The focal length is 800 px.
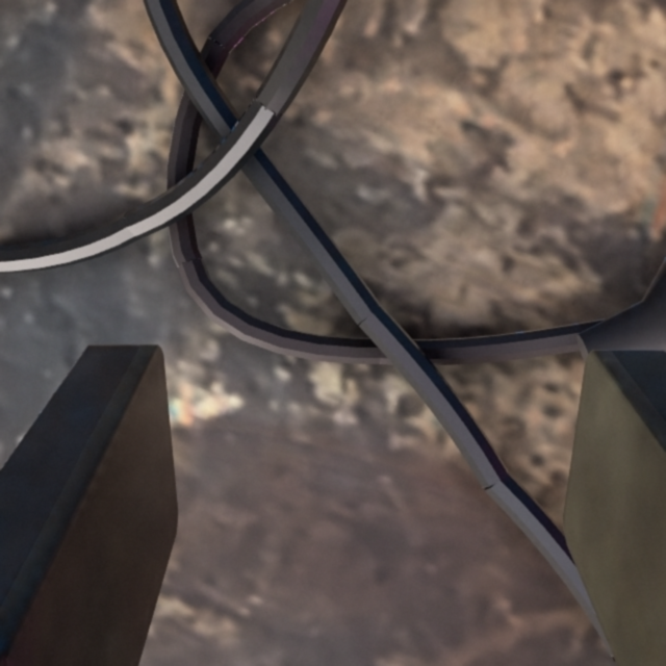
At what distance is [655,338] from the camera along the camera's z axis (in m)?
0.195

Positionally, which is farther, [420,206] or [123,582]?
[420,206]

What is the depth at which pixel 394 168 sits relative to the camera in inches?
8.72

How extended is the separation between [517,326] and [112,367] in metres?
0.166

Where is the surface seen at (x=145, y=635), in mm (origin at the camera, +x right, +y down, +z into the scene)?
(-16, 25, 68)

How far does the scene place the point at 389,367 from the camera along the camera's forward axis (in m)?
0.223

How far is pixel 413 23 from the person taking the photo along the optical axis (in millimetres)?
220

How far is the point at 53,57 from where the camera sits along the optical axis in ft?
0.764

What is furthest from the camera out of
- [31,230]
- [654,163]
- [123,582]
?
[31,230]

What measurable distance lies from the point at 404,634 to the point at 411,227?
11.3cm

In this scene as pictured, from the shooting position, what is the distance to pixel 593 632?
0.714ft

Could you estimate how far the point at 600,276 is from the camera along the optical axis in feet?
0.706

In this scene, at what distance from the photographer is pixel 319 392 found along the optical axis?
0.225 metres

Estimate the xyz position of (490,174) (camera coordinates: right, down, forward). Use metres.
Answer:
(0.043, -0.043, 0.218)

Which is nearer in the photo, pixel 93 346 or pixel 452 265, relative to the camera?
pixel 93 346

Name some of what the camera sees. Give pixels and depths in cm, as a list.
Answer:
- black cable (143, 219): 21.3 cm

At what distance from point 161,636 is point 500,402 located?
11.8 cm

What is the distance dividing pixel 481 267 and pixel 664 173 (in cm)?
5.4
